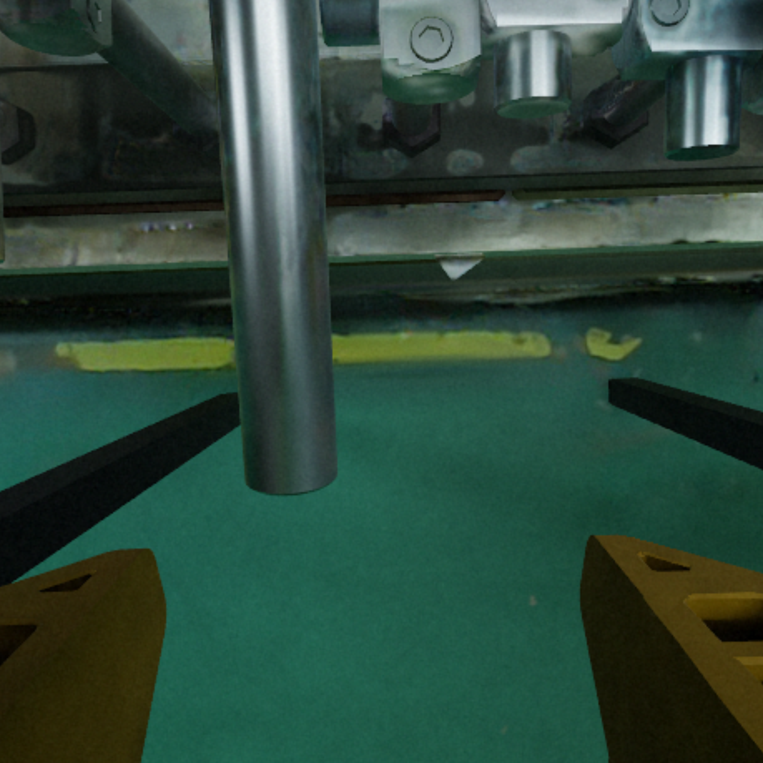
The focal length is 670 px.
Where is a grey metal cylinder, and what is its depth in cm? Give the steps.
Location: (268, 90)
Opposite edges: (226, 233), (327, 228)
Size in pixels = sqrt((327 - 226)^2 + (233 - 228)^2) = 101 px
Real size ≈ 2.4 cm
Distance from the camera = focal length * real size / size in pixels = 670 * 2.4 / 101 = 15.9 cm
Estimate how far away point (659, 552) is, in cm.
8.6
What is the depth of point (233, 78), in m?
0.148
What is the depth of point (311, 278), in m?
0.159
